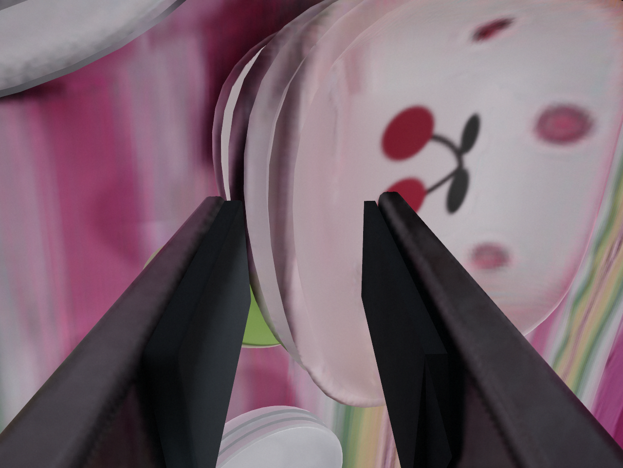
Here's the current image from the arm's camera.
To point right at the spot at pixel 100,56, the image-frame shift for the gripper is up.
The lateral offset of the spot at pixel 100,56 from the gripper fingertips is 0.035m to the left.
Moving straight along its axis, the tool tip reaches the level of the spot at pixel 586,232 after 0.056m.
Straight-line range from the fingertips to the spot at pixel 598,194: 0.110m.
The off-center distance of the spot at pixel 586,232 from the gripper centerline is 0.094m to the right.
